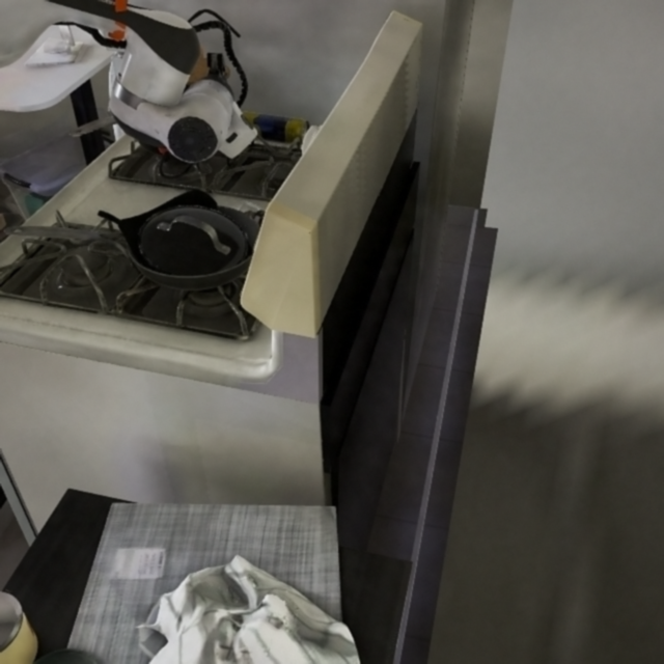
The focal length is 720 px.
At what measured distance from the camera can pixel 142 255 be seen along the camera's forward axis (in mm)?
1078

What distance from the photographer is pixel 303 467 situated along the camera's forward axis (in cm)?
107.9

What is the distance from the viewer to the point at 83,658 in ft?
2.763

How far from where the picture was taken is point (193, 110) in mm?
1034

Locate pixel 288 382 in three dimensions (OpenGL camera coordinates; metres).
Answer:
(-0.058, -0.068, -0.968)

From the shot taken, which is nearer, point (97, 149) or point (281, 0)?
point (281, 0)

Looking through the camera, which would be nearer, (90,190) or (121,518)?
(121,518)

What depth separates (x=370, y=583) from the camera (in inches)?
36.89

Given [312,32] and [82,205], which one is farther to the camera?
[312,32]

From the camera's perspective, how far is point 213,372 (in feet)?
3.275

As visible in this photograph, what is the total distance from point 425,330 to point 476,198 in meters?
0.782

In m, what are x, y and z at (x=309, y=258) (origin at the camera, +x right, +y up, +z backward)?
(-0.026, 0.084, -0.827)

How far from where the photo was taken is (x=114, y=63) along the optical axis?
162.2 cm

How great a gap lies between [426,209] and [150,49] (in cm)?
86.1

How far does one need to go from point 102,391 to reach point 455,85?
128.4 cm

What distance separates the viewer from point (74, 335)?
103.6 cm

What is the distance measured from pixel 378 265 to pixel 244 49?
2.021ft
